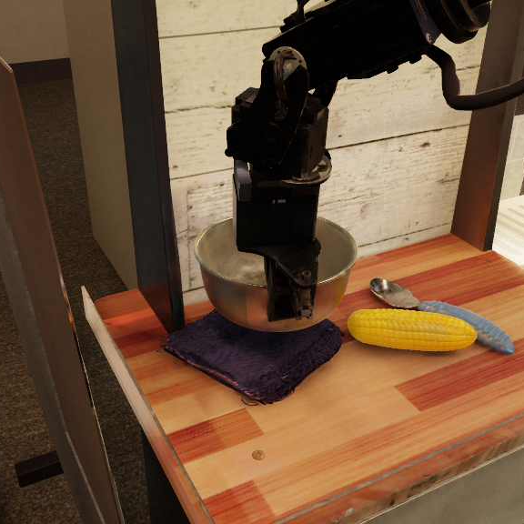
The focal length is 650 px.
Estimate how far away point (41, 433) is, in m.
1.15
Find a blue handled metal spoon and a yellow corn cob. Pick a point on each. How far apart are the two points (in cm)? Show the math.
Blue handled metal spoon: pixel (498, 341), depth ≈ 49.9 cm
Yellow corn cob: pixel (382, 330), depth ≈ 49.1 cm
Gap in the image plane ≈ 9.2 cm
Depth gap = 49.9 − 49.1 = 0.8 cm
Total distance = √(gap in the image plane² + depth gap²) = √(9.2² + 0.8²) = 9.2 cm
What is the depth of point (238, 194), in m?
0.35
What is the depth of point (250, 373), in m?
0.46
